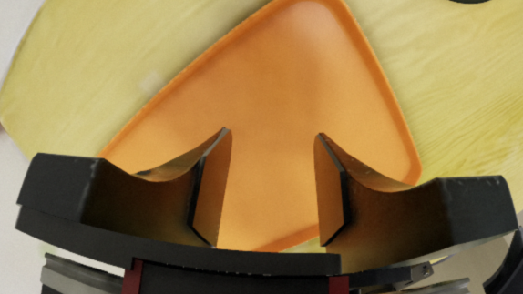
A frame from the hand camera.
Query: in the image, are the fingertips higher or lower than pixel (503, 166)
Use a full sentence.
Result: The fingertips are higher in the image.
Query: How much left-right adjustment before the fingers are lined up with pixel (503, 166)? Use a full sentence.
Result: Laterally, pixel (503, 166) lies away from the gripper tips by 303 mm right.
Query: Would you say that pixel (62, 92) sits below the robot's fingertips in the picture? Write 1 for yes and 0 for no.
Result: 0.
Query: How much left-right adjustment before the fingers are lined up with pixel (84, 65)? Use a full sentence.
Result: Lining my fingers up with pixel (84, 65) takes a sideways move of 170 mm left.
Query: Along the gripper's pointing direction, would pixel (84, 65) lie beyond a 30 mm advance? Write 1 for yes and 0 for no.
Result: 1
